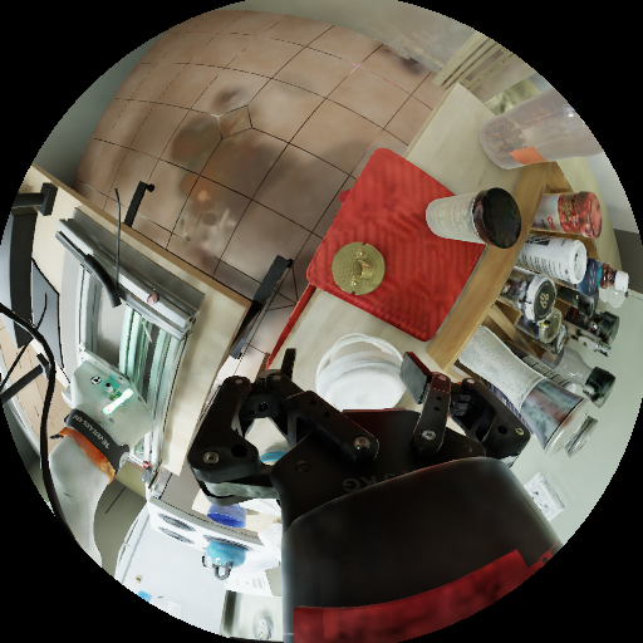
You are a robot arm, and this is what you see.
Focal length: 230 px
Question: tool tip to the spice jar near 549,211, distance please
A) 31.1 cm B) 18.6 cm
Answer: A)

Question: How far ahead of the fingertips is the gold coffee filter press near 368,270, measured along the gripper's pointing direction?
A) 5.9 cm B) 3.6 cm
Answer: A)

Question: Where is the gold coffee filter press near 368,270 vertically relative to where my hand is pointing, in the wrist camera image?
A) down 6.1 cm B) up 6.1 cm
Answer: B)

